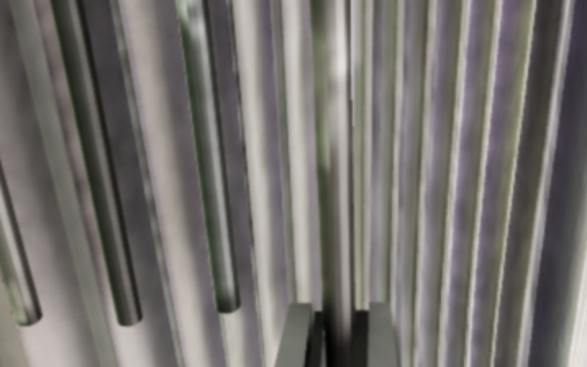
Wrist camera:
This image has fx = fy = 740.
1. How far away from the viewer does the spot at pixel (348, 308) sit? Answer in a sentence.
The camera depth at the spot at pixel (348, 308) is 5.2 in.
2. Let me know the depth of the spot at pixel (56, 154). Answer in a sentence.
The spot at pixel (56, 154) appears at a camera distance of 7.2 in.
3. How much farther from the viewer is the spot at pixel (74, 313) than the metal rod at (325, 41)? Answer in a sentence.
The depth offset of the spot at pixel (74, 313) relative to the metal rod at (325, 41) is 4.2 in.
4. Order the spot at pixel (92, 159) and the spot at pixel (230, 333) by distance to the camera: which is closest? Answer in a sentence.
Of the spot at pixel (92, 159) and the spot at pixel (230, 333), the one in front from the camera's view is the spot at pixel (92, 159).
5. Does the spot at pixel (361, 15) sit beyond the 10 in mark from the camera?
no
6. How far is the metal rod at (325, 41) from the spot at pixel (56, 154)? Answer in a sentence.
The metal rod at (325, 41) and the spot at pixel (56, 154) sit about 3.9 in from each other.
